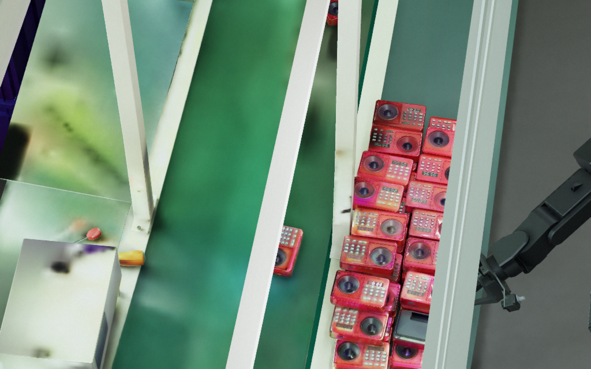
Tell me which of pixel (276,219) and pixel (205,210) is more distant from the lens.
Pixel (205,210).
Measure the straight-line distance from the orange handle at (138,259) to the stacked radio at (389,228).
0.54 meters.
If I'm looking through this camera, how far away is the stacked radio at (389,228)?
3.43 meters.
